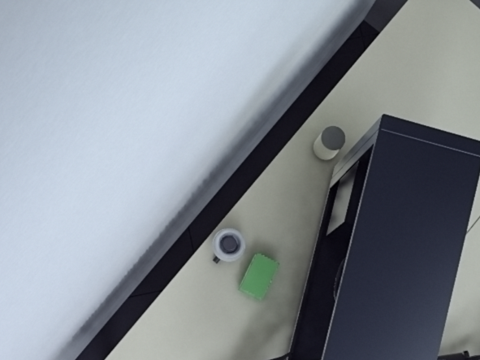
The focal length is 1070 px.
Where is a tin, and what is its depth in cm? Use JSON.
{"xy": [330, 147], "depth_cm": 211.3}
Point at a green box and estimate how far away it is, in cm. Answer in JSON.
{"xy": [257, 274], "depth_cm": 211.9}
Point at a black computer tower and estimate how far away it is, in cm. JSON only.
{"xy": [422, 179], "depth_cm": 178.4}
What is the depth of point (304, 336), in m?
2.17
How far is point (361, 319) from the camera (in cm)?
175.5
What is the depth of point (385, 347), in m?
1.75
